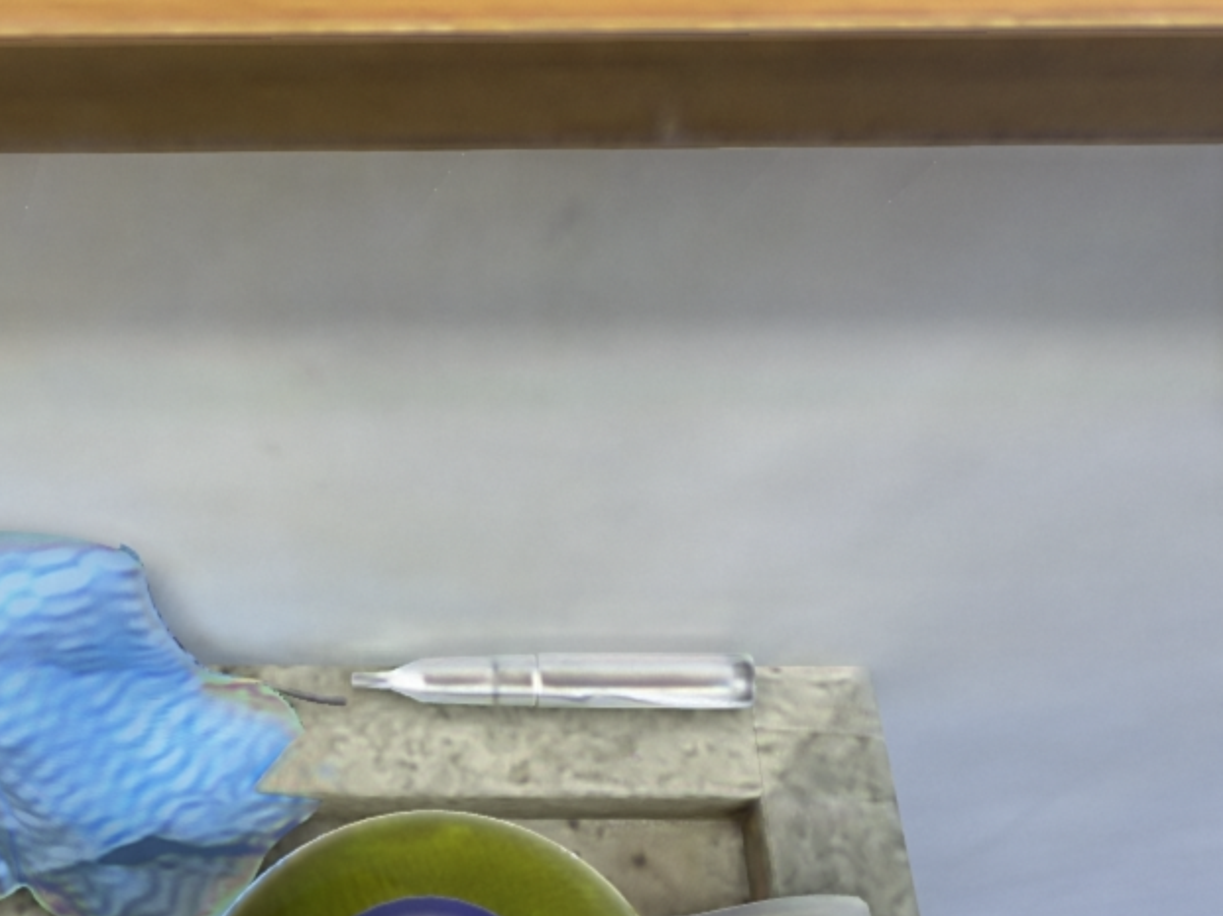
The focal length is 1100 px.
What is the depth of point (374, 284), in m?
0.184
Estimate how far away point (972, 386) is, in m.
0.208
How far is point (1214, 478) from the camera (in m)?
0.236
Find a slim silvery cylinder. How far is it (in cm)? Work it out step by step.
Position in the image: (700, 671)
Endpoints: (352, 680), (754, 680)
Span in the image = 754 - 352 = 402 px
True span ≈ 11.1 cm
Distance = focal length × true span / span in the image = 1100 × 11.1 / 402 = 30.4 cm
